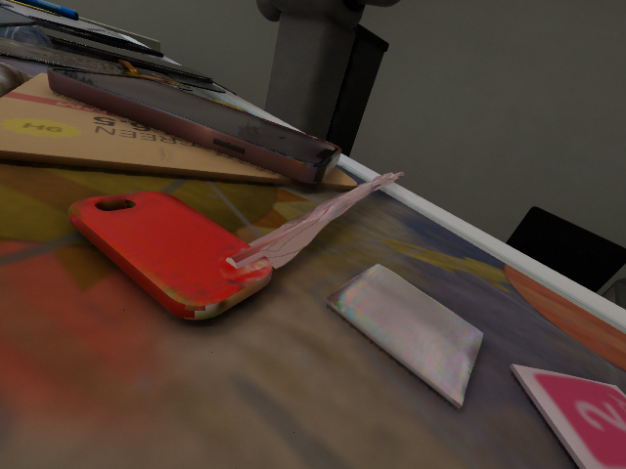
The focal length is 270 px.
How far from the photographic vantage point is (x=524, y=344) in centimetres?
7.8

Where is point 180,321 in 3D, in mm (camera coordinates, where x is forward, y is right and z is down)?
(57, -26, 18)

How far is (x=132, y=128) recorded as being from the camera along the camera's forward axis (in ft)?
0.442

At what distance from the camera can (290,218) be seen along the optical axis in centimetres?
10.8

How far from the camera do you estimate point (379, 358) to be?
61mm

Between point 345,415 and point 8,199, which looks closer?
point 345,415

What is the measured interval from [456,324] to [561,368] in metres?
0.035

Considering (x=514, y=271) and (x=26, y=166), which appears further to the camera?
(x=514, y=271)

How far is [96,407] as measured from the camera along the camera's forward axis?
0.041 m

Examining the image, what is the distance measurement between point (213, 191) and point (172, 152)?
31 mm

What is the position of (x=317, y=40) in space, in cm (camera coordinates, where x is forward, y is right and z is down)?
(52.0, 1.2, -37.2)

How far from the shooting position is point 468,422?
0.052 metres

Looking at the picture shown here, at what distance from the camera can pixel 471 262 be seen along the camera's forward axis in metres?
0.119

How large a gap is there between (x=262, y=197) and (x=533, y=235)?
147.9cm

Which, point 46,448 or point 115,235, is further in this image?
point 115,235

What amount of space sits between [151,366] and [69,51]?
0.388 meters

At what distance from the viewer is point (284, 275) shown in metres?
0.077
